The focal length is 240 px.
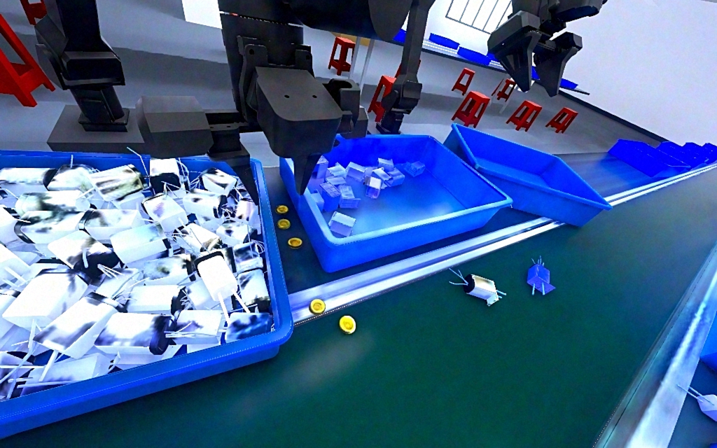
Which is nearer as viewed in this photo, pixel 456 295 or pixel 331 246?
pixel 331 246

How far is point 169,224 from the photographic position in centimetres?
27.8

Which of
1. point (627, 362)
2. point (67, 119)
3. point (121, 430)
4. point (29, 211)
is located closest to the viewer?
point (121, 430)

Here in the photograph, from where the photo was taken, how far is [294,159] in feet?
0.884

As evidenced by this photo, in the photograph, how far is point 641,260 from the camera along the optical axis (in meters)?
0.657

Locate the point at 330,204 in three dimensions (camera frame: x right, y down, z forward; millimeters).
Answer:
(-51, -37, 435)

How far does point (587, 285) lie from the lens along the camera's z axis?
0.516m

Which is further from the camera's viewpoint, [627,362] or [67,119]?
[67,119]

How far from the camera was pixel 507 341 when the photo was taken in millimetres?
368

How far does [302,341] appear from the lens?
29.1 centimetres

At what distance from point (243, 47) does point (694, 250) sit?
4.612 ft

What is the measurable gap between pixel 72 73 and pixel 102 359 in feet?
1.426

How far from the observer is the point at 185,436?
8.37 inches

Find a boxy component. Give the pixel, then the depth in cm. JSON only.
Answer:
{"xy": [245, 262], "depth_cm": 28.3}

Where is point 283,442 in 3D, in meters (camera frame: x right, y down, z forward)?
(-0.072, 0.210, 0.227)

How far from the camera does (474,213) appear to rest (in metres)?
0.431

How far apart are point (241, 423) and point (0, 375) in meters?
0.174

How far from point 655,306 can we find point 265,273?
2.722 ft
